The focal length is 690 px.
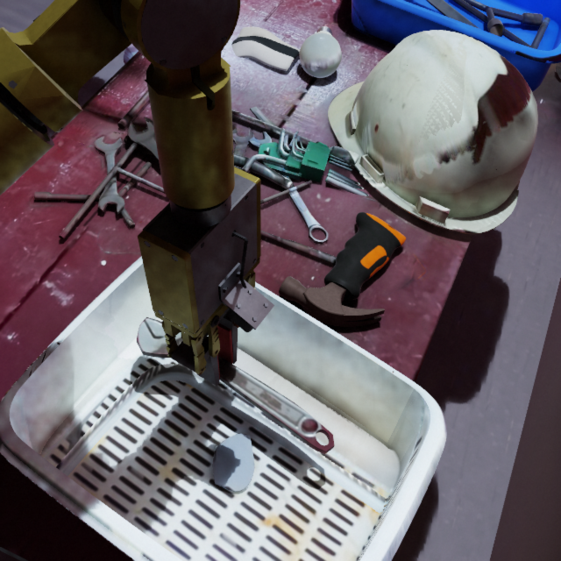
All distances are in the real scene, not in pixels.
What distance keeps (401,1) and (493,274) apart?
4.243 feet

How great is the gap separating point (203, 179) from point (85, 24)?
0.361 feet

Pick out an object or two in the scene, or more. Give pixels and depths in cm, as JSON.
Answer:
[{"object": "adjustable wrench", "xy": [276, 403], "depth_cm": 63.3}, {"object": "white led bulb", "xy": [324, 62], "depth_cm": 94.5}, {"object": "white hard hat", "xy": [439, 112], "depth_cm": 78.3}]

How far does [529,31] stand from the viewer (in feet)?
3.634

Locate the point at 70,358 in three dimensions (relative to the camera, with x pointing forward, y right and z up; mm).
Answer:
(624, -189, -70)

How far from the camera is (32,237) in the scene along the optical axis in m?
0.771

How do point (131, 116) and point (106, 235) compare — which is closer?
point (106, 235)

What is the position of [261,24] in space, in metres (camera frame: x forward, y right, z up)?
(1.040, -0.028, 0.383)

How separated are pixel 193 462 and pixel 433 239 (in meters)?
0.396

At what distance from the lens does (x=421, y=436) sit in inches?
24.35

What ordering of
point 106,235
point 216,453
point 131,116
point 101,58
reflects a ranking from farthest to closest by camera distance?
point 131,116 > point 106,235 > point 216,453 > point 101,58

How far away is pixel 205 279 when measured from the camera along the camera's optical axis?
1.616 feet

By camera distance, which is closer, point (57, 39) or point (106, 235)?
point (57, 39)

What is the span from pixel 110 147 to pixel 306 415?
43.1 centimetres

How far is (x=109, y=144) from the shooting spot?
2.810 feet

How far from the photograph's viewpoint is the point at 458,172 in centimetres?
80.2

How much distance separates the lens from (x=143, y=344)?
0.647 meters

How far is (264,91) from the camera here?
3.136 ft
